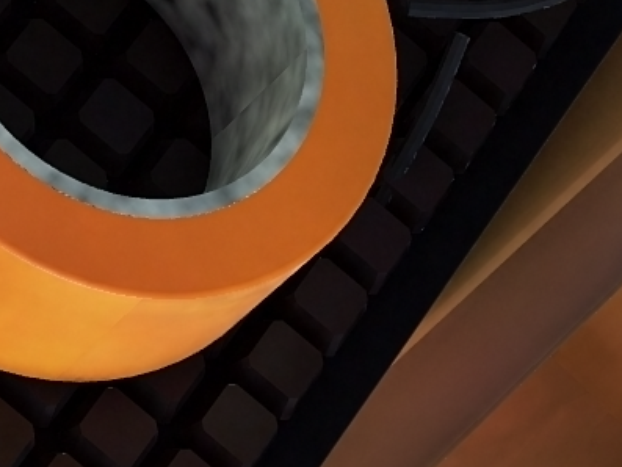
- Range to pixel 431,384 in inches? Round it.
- About 41 inches.
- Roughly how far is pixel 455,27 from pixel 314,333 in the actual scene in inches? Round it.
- About 3 inches.
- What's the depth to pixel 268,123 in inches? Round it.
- About 36 inches.
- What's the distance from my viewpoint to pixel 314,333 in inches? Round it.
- About 38 inches.
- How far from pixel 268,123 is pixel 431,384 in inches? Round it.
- About 5 inches.
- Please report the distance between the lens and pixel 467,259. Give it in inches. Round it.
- About 39 inches.
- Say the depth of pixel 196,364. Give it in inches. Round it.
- About 37 inches.
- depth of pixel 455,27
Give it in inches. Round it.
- About 39 inches.
